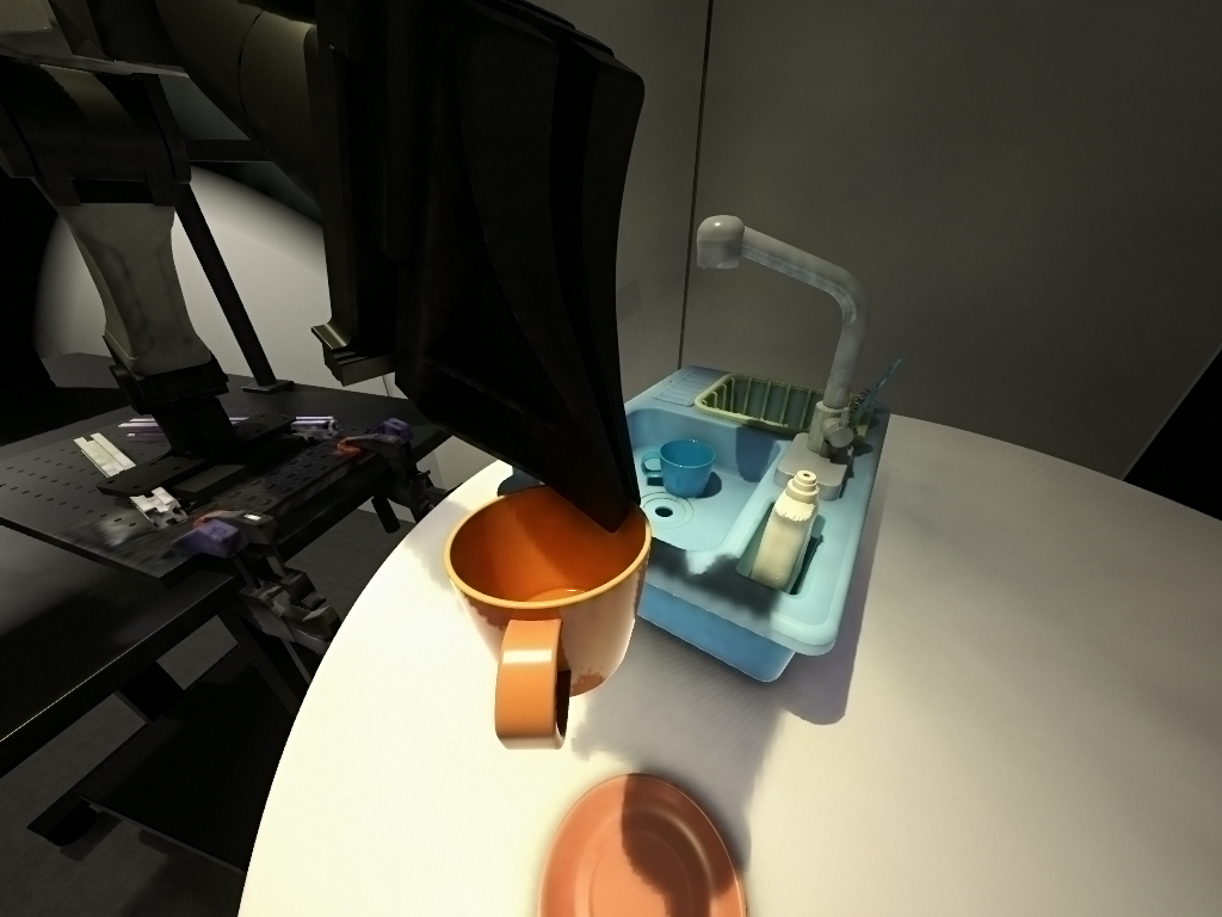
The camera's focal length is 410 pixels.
<question>If you stretched a string from the cream bottle at [779, 528] straight to the yellow green dish rack at [813, 389], how long would it be?</question>
<answer>31.8 centimeters.</answer>
<question>open gripper how much for the blue cup at [682, 471]?</question>
<answer>7.0 centimeters.</answer>
